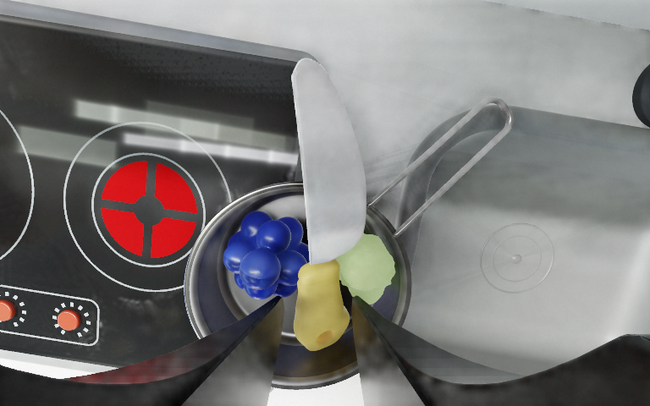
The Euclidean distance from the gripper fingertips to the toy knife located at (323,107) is 9 cm.
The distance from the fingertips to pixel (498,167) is 17 cm.
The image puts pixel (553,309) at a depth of 22 cm.
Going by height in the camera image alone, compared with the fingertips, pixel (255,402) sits lower.
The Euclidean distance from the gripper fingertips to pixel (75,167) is 14 cm.
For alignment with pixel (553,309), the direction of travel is right.
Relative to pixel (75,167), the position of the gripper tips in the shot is lower.
